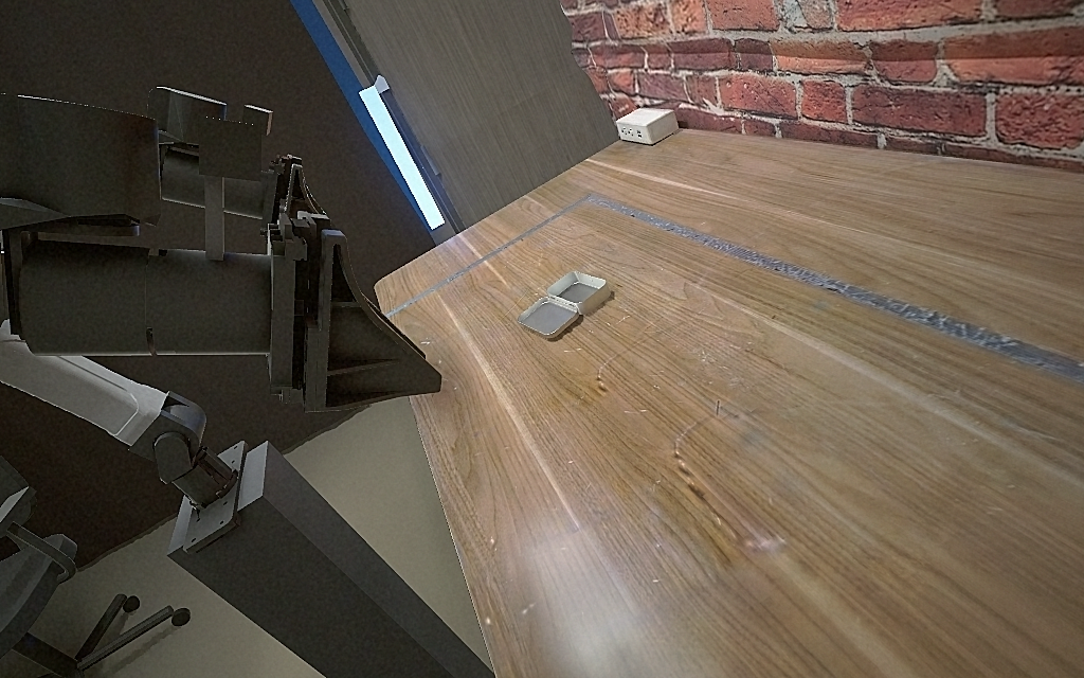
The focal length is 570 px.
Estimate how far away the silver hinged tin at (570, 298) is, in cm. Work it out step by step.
Real size ≈ 12.4 cm
Edge pixels: (529, 329), (597, 278)
Apparent size = √((597 - 529)² + (329 - 278)²) = 85 px
Depth = focal length × real size / apparent size = 570 × 12.4 / 85 = 83.2 cm
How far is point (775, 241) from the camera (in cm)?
72.0
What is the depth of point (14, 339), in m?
0.636
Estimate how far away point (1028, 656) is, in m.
0.305
